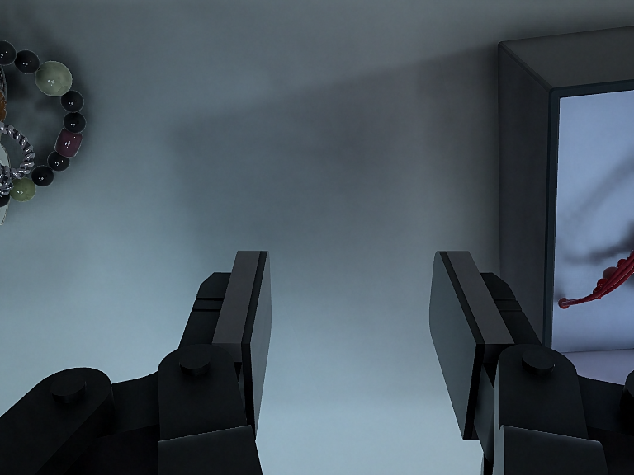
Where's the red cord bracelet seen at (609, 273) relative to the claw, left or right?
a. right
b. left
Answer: a. right
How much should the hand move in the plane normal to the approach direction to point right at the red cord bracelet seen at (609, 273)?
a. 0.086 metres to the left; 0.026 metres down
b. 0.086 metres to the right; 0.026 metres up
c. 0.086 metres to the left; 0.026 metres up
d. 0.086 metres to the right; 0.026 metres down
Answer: d. 0.086 metres to the right; 0.026 metres down
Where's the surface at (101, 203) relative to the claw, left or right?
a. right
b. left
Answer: b. left
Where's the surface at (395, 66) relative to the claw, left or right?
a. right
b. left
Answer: a. right
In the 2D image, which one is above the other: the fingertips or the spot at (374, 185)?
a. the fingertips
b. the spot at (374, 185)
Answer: b. the spot at (374, 185)
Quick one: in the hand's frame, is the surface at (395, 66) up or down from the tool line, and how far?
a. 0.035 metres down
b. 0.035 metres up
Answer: b. 0.035 metres up
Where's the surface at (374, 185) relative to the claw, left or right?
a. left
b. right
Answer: b. right
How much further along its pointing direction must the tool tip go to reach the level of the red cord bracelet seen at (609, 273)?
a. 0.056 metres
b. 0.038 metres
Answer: a. 0.056 metres
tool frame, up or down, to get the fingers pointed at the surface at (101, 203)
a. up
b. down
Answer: b. down
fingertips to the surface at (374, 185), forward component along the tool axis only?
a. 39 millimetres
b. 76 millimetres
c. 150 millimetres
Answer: b. 76 millimetres
